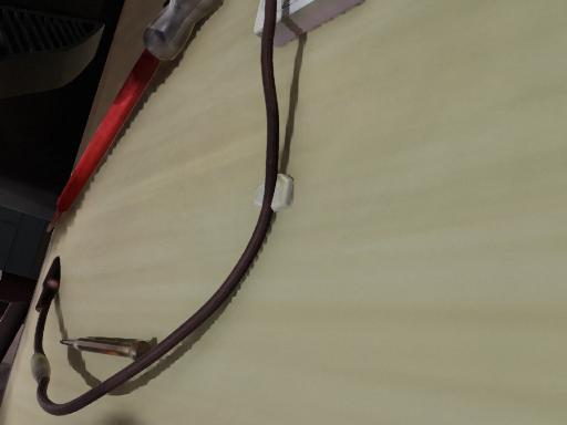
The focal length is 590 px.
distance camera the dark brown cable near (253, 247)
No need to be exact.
0.16 metres
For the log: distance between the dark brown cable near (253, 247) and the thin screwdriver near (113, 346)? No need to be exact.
0.07 metres
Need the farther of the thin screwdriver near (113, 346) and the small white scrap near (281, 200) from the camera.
The thin screwdriver
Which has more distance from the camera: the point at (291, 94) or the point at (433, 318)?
The point at (291, 94)
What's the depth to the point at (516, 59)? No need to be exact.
0.11 metres
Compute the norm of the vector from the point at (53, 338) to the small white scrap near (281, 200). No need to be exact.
0.16 metres
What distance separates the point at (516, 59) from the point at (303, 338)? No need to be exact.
0.07 metres
